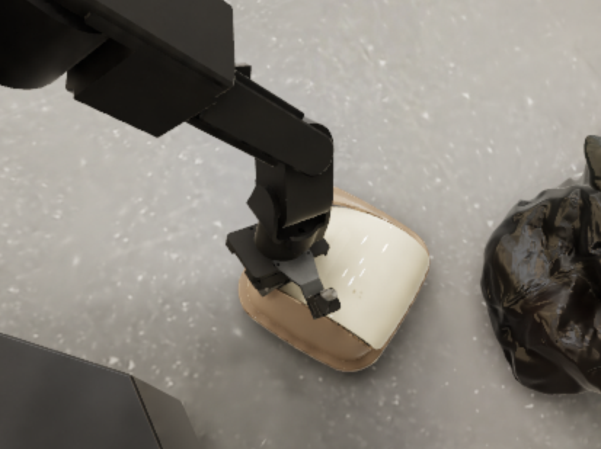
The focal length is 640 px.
> Compute the depth of the full black garbage bag seen at 563,282 in camera coordinates.
71.7 centimeters
> camera to the spot at pixel 315,96 distance pls
96.8 centimeters
> Could you tell me how far apart the spot at pixel 31,102 and the full black garbage bag seen at 563,282 really are?
77.4 centimeters
> Between the spot at pixel 569,147 and the spot at pixel 124,130, what's the distance?
64.9 centimeters
> Give me the direct distance from the spot at pixel 405,217 to the spot at pixel 425,6.
36.7 centimeters
> How far is the spot at pixel 31,102 from where the picture was taken?
97.7 centimeters
> Work out how far the spot at pixel 355,404 is from the camera's viewpoint.
80.0 centimeters
> How far off is the spot at pixel 425,6 from whoever took this picture?
102.4 centimeters
